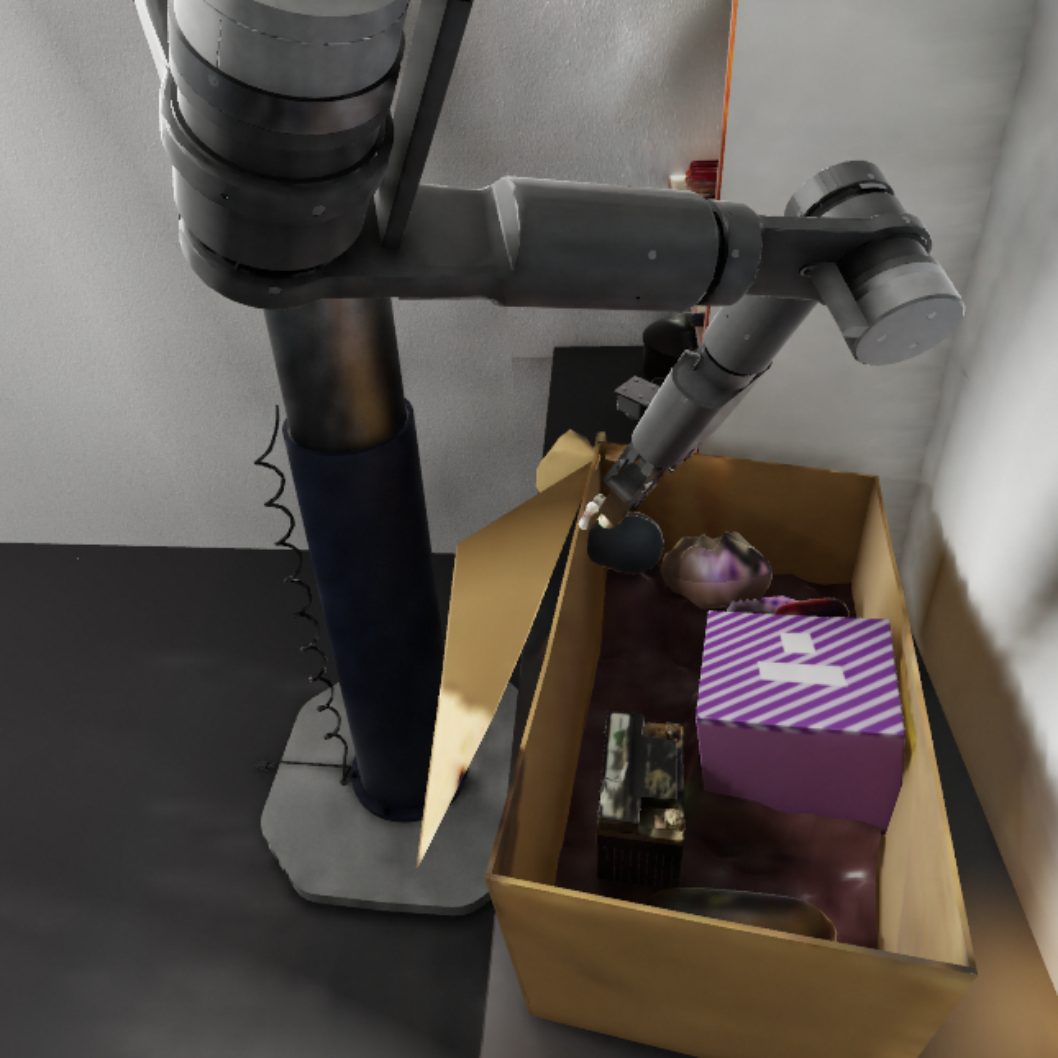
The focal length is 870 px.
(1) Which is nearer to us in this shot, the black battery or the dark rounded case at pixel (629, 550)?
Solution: Between the black battery and the dark rounded case at pixel (629, 550), the one closer to the camera is the black battery.
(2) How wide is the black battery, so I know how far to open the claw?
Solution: Measured across, the black battery comes to 2.9 in.
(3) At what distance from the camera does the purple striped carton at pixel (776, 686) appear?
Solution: The camera sees the purple striped carton at pixel (776, 686) at a depth of 29.9 in.
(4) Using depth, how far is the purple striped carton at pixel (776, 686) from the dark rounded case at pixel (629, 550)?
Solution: The actual distance between the purple striped carton at pixel (776, 686) and the dark rounded case at pixel (629, 550) is close to 9.3 in.
